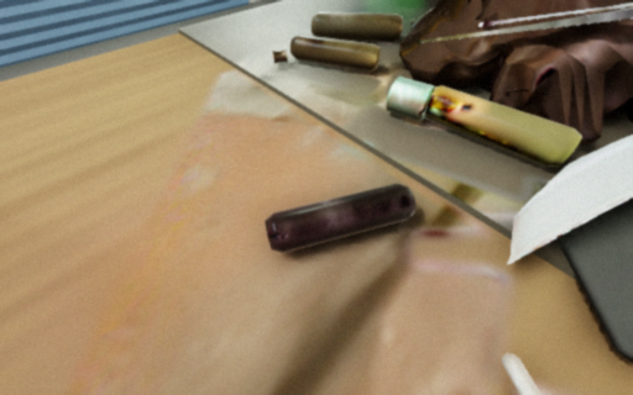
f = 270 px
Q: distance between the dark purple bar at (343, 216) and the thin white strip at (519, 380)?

approximately 0.053 meters

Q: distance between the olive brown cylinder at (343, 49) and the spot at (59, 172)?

approximately 0.139 meters

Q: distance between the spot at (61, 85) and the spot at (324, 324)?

approximately 0.192 meters

